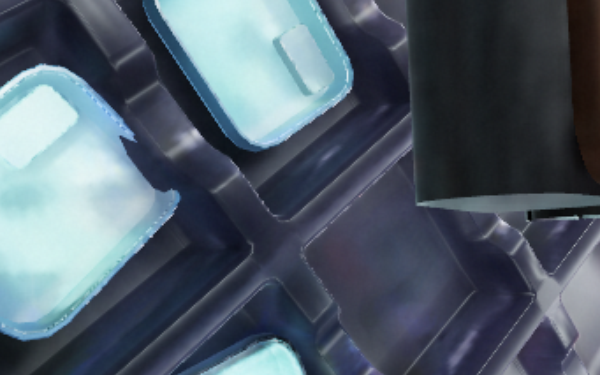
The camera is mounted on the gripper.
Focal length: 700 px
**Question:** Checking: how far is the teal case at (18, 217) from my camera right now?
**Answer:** The teal case at (18, 217) sits about 15.1 centimetres away.

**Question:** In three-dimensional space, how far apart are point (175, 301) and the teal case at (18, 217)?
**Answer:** Best guess: 3.3 centimetres.

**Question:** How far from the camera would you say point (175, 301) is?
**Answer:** 14.8 centimetres or so.

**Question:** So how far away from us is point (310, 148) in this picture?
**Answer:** Estimated at 18.5 centimetres.

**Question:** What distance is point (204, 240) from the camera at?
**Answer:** It's roughly 16.3 centimetres from the lens.

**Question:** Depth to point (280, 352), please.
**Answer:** I'd estimate 17.1 centimetres.

